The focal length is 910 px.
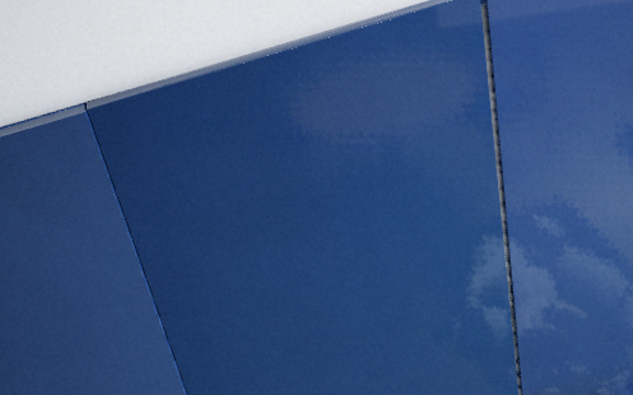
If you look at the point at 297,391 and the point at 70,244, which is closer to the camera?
the point at 70,244

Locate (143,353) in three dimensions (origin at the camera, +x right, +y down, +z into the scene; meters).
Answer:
(-0.206, 0.186, 1.068)

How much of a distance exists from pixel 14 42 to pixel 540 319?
0.743 m

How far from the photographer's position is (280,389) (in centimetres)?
114.9

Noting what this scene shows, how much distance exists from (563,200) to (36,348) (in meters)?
0.654

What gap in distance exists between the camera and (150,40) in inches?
36.52

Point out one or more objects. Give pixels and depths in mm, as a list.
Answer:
- cupboard door (279,244): 1049 mm

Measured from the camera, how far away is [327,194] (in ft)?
3.399

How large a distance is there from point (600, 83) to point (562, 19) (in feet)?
0.325

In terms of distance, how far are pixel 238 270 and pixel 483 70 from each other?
356mm

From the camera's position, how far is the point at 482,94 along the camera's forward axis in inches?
40.56

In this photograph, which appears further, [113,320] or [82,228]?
[113,320]

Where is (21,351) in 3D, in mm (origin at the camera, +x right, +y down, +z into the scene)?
(-340, 177, 1022)

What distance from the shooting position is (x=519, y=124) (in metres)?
1.059

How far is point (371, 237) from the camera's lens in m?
1.079

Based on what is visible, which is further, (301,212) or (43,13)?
(301,212)

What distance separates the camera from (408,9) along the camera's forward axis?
0.972 meters

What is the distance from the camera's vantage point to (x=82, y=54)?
91.5cm
